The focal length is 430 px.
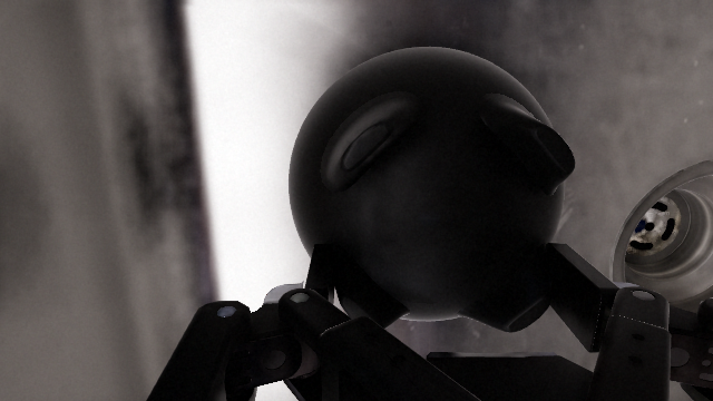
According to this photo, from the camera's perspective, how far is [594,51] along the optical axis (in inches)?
7.37

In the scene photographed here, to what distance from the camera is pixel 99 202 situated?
6.51 inches

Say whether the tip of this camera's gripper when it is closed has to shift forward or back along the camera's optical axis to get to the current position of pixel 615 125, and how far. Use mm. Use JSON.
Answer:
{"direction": "forward", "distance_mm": 26}

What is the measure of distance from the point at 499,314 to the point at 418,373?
0.09 meters

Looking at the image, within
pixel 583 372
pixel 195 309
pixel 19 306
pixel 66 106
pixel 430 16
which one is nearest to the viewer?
pixel 583 372

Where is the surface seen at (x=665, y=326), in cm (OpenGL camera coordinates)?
(7.4, -3.0, -10.2)

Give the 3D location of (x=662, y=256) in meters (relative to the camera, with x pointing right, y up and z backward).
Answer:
(0.196, -0.036, -0.274)

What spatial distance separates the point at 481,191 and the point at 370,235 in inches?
1.59

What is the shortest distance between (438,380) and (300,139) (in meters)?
0.12

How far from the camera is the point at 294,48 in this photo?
0.19 m

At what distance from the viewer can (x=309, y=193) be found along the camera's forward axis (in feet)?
0.53

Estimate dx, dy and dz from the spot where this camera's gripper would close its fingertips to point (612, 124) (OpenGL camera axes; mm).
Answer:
(87, 57, -26)

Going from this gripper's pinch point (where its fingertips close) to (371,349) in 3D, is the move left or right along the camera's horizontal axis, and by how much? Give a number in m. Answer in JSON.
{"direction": "left", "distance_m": 0.027}

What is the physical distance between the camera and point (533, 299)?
0.489 feet

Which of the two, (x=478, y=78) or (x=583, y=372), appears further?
(x=478, y=78)

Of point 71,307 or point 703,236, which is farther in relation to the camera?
point 703,236

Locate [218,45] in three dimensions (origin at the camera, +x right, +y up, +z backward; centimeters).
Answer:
(-5.9, 6.7, -18.5)

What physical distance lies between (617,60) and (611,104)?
0.062 feet

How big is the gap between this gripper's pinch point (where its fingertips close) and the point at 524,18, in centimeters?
10.9

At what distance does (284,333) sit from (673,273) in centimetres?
26.1

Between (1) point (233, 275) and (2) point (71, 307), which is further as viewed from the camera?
(1) point (233, 275)

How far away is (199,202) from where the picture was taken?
0.20 meters

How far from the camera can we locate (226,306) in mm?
110

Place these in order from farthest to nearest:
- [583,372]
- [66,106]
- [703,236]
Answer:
[703,236] > [66,106] > [583,372]

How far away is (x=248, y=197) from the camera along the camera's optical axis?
20.3cm

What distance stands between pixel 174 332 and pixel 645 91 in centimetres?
24.7

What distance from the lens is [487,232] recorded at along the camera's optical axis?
0.475 ft
